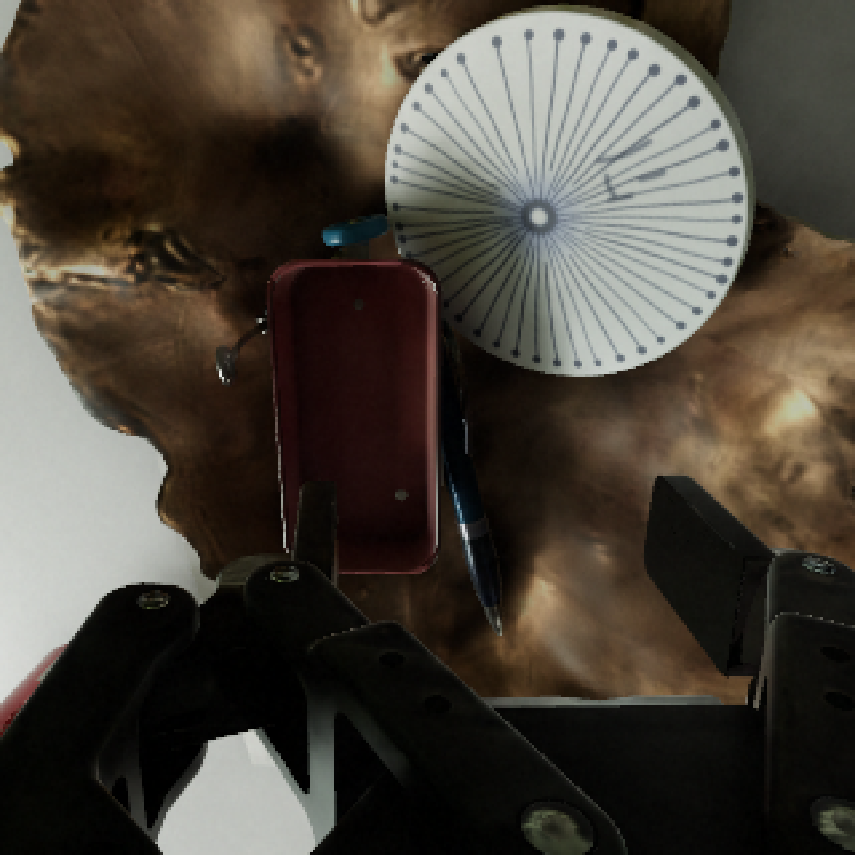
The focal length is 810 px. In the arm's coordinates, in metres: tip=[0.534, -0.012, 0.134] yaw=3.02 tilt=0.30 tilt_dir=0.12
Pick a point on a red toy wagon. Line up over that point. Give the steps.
Red toy wagon: pixel (351, 308)
Where the gripper would land: (526, 364)
Error right in the image ≈ -0.054 m
Error up in the image ≈ 0.018 m
Image right, in the arm's axes = (cos(yaw), sin(yaw)) = (cos(3.02), sin(3.02)) = (-0.993, 0.121)
Image up, in the arm's axes = (-sin(yaw), cos(yaw)) = (-0.121, -0.993)
Move = error right · image right + error up · image up = -0.054 · (-0.993, 0.121) + 0.018 · (-0.121, -0.993) = (0.051, -0.024) m
Goal = tip + move = (0.534, -0.012) + (0.051, -0.024) = (0.585, -0.036) m
Distance to move = √(0.051² + (-0.024)²) = 0.056 m
Lined up already (within 0.02 m)? 0.056 ≥ 0.02, so no
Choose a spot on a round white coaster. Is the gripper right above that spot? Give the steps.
Round white coaster: pixel (597, 204)
Where the gripper would land: (526, 364)
Error right in the image ≈ 0.015 m
Error up in the image ≈ 0.052 m
Image right, in the arm's axes = (cos(yaw), sin(yaw)) = (cos(3.02), sin(3.02)) = (-0.993, 0.121)
Image up, in the arm's axes = (-sin(yaw), cos(yaw)) = (-0.121, -0.993)
Move = error right · image right + error up · image up = 0.015 · (-0.993, 0.121) + 0.052 · (-0.121, -0.993) = (-0.021, -0.050) m
Goal = tip + move = (0.534, -0.012) + (-0.021, -0.050) = (0.513, -0.062) m
Distance to move = √((-0.021)² + (-0.050)²) = 0.054 m
Lined up (within 0.02 m)? 0.054 ≥ 0.02, so no
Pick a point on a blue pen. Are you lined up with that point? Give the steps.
Blue pen: pixel (479, 565)
Where the gripper would land: (526, 364)
Error right in the image ≈ -0.010 m
Error up in the image ≈ -0.076 m
Image right, in the arm's axes = (cos(yaw), sin(yaw)) = (cos(3.02), sin(3.02)) = (-0.993, 0.121)
Image up, in the arm's axes = (-sin(yaw), cos(yaw)) = (-0.121, -0.993)
Move = error right · image right + error up · image up = -0.010 · (-0.993, 0.121) + (-0.076) · (-0.121, -0.993) = (0.019, 0.074) m
Goal = tip + move = (0.534, -0.012) + (0.019, 0.074) = (0.553, 0.062) m
Distance to move = √(0.019² + 0.074²) = 0.076 m
Lined up (within 0.02 m)? 0.076 ≥ 0.02, so no
